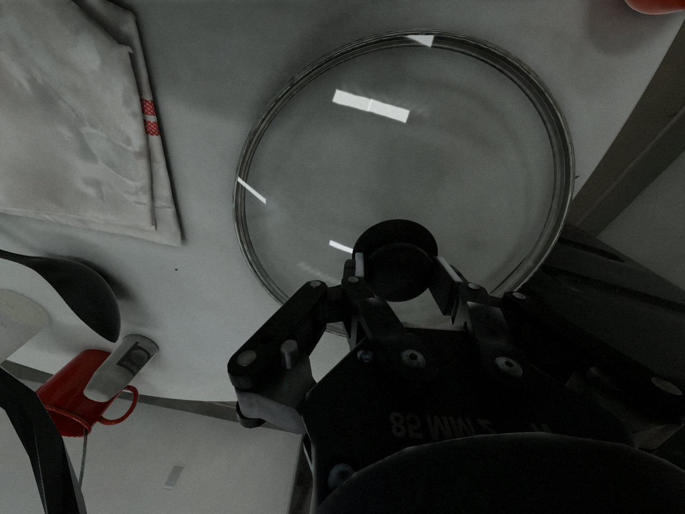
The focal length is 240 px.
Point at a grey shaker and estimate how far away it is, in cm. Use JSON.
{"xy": [102, 382], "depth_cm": 27.4}
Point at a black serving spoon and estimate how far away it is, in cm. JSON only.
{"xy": [97, 301], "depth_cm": 23.6}
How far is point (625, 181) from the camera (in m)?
0.835
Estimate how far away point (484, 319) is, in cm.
8.7
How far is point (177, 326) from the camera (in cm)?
30.8
